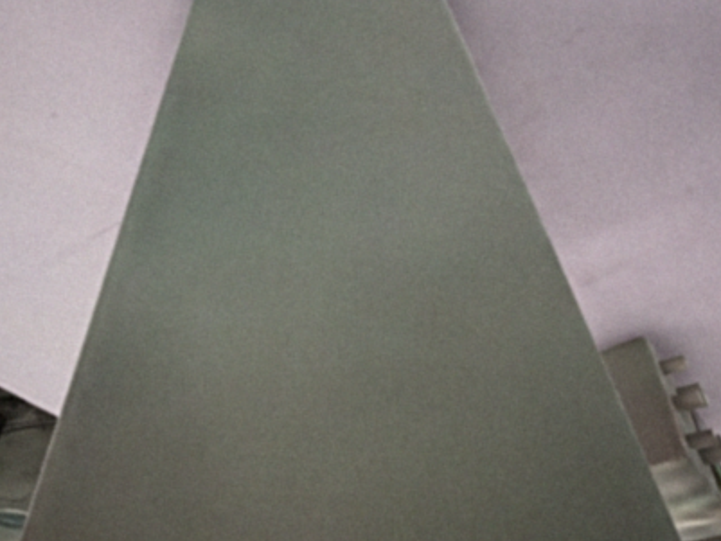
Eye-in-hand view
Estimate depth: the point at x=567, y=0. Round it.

20 centimeters

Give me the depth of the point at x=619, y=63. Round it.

22 centimeters

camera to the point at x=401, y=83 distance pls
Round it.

14 centimeters

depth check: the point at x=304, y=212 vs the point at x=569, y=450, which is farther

The point at x=304, y=212

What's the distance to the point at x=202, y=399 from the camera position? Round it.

8 centimeters

